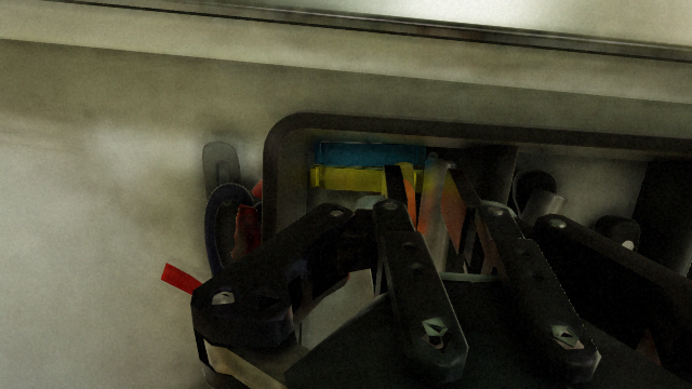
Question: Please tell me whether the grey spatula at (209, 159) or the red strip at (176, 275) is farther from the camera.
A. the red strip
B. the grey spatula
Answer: A

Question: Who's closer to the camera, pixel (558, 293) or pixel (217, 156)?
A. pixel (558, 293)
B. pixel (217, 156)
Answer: A

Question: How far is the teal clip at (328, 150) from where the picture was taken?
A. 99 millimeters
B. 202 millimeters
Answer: B

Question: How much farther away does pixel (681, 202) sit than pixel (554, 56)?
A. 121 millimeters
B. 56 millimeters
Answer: A

